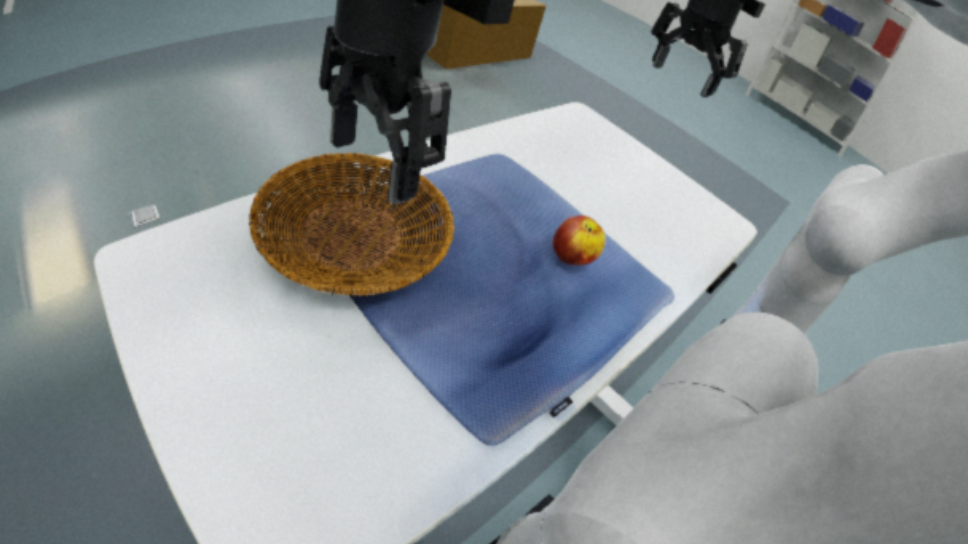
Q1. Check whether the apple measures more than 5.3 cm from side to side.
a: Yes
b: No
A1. a

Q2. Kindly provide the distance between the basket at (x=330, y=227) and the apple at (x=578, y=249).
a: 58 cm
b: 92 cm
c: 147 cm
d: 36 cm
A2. d

